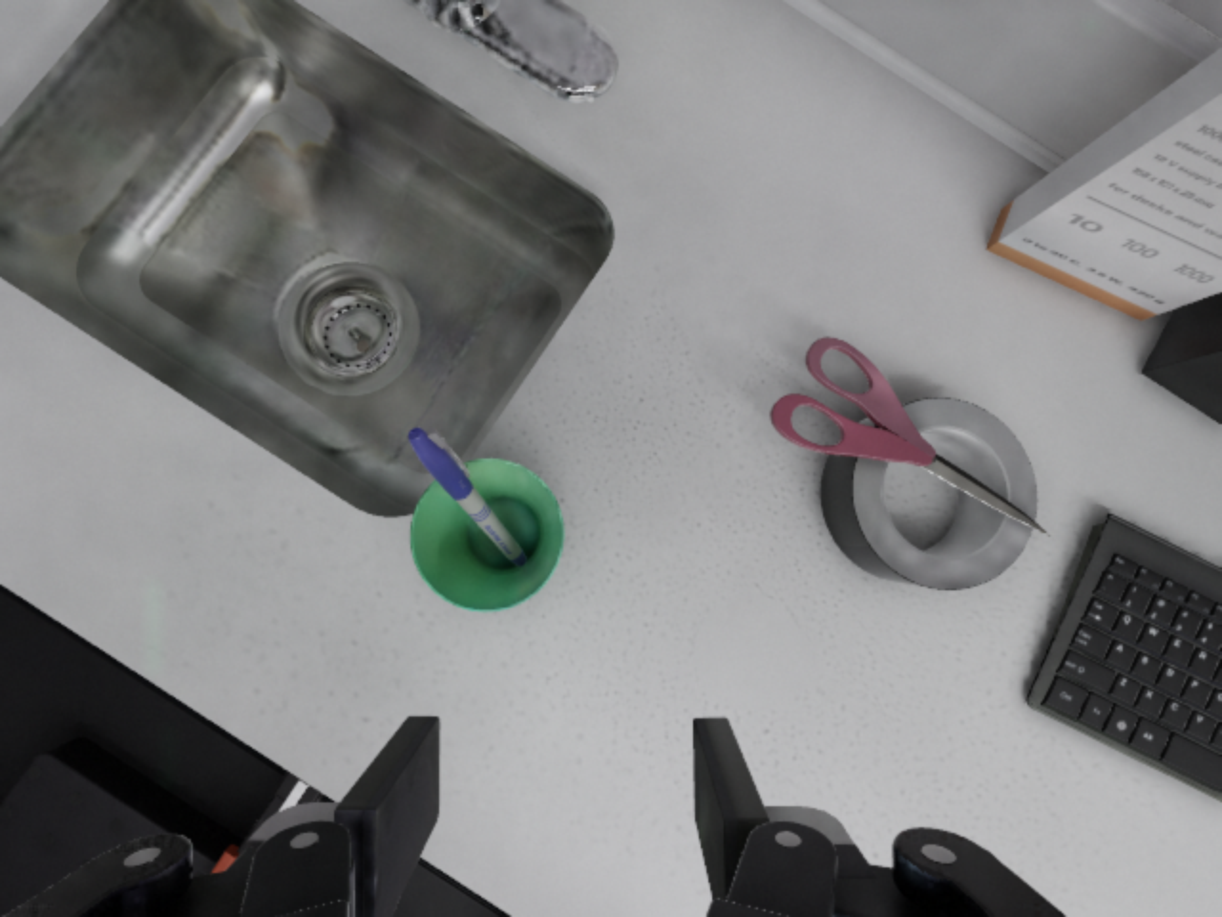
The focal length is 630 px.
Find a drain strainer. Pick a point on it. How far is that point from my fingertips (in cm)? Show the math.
Where the fingertips would meet: pixel (569, 756), depth ≈ 13.7 cm
Drain strainer: pixel (344, 325), depth ≈ 59.9 cm
Forward = object depth - fingertip depth = 59.9 - 13.7 = 46.2 cm
Right of the fingertips ≈ -24.3 cm
Down from the fingertips ≈ -19.0 cm
Straight-line distance = √(forward² + right² + down²) = √(46.2² + (-24.3)² + (-19.0)²) = 55.6 cm
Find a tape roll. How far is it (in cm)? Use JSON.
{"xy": [862, 490], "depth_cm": 37.3}
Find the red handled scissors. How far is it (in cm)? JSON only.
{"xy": [898, 442], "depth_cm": 37.1}
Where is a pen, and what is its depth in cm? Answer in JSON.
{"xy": [489, 520], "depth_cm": 34.9}
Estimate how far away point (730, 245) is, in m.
0.435
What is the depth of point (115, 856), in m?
0.083
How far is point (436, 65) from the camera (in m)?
0.435
